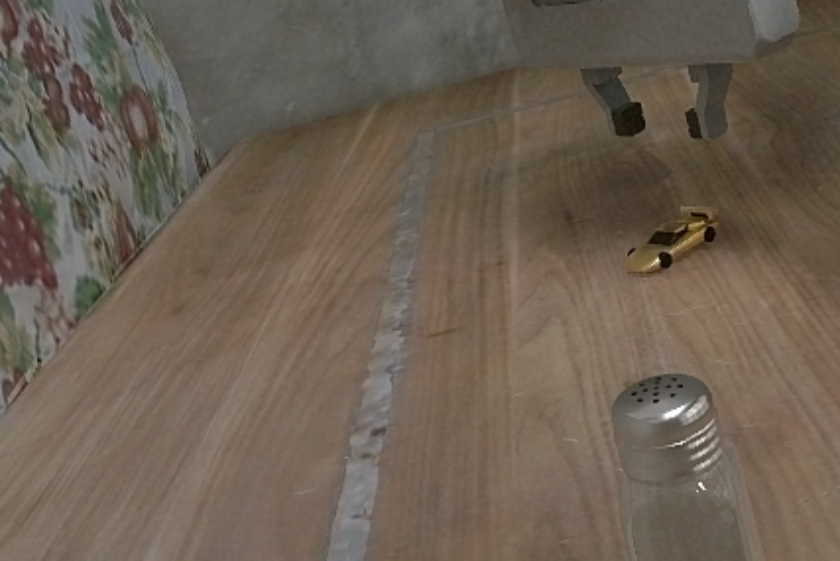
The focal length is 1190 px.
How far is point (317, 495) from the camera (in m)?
0.568
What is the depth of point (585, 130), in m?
1.050
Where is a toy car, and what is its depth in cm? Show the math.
Position in the image: (660, 250)
Edges: (626, 267), (717, 211)
Size in pixels = √((717 - 626)² + (267 - 211)²) = 107 px
Real size ≈ 6.8 cm
Depth = focal length · real size / size in pixels = 1190 · 6.8 / 107 = 75.6 cm
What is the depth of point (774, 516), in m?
0.459
